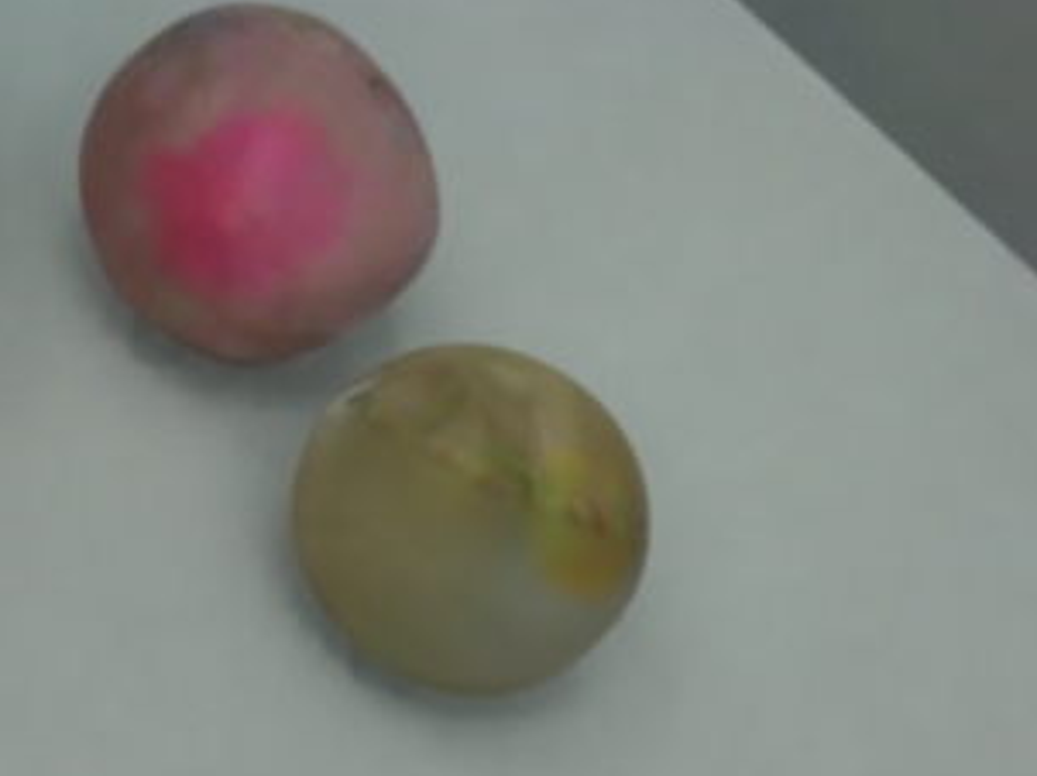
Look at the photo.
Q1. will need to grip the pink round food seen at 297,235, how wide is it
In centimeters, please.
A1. roughly 6.9 cm

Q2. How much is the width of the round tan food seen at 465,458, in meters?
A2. roughly 0.067 m

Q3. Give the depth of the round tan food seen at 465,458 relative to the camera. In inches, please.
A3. roughly 11.3 in

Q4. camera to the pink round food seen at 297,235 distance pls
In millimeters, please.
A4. roughly 302 mm

